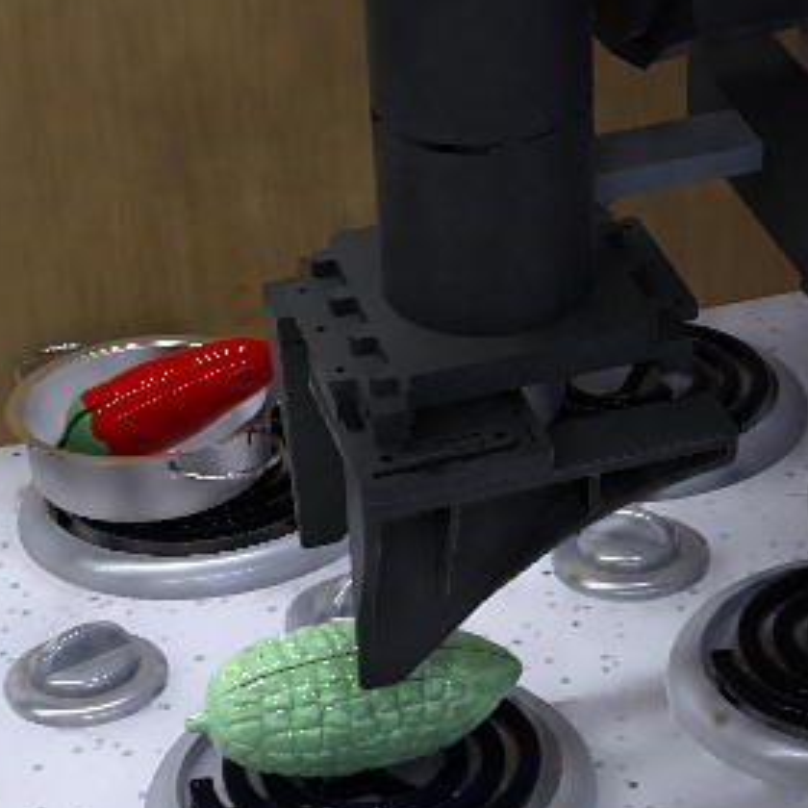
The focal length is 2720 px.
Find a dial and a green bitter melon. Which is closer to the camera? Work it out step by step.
Dial: at (93, 662), depth ≈ 85.4 cm
Green bitter melon: at (304, 702), depth ≈ 75.1 cm
Depths: 75.1 < 85.4
Closer: green bitter melon
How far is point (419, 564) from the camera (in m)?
0.716
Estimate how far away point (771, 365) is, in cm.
99.9
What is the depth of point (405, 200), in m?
0.681
